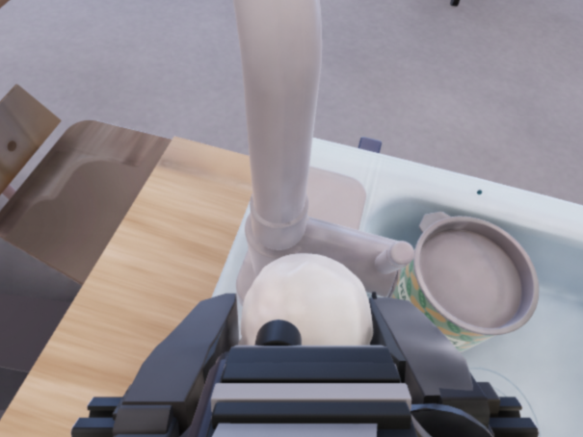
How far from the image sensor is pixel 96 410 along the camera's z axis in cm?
9.5

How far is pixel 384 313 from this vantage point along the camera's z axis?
115mm

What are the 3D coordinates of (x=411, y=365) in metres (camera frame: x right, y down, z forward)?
(0.027, 0.033, 0.090)

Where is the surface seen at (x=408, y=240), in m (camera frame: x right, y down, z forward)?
(0.079, 0.014, 0.265)

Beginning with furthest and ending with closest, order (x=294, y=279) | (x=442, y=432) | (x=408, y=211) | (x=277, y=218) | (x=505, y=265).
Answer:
(x=408, y=211)
(x=505, y=265)
(x=277, y=218)
(x=294, y=279)
(x=442, y=432)

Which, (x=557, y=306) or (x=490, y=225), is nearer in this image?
(x=490, y=225)

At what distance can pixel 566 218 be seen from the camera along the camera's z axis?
0.231m

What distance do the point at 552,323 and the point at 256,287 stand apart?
0.770 feet

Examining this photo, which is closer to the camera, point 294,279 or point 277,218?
point 294,279

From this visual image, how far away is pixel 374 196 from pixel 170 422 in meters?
0.176

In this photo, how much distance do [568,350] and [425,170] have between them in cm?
14.4

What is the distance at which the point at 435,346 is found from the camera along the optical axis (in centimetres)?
9.6

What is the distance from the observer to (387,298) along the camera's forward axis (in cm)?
12.6

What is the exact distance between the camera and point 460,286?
21.4 centimetres

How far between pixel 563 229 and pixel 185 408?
9.13 inches

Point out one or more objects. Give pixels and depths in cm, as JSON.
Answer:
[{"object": "toy faucet spout", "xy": [281, 208], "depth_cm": 13.4}, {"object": "toy faucet knob", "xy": [393, 259], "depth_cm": 12.6}]

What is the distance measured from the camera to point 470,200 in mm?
234

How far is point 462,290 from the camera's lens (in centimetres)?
21.3
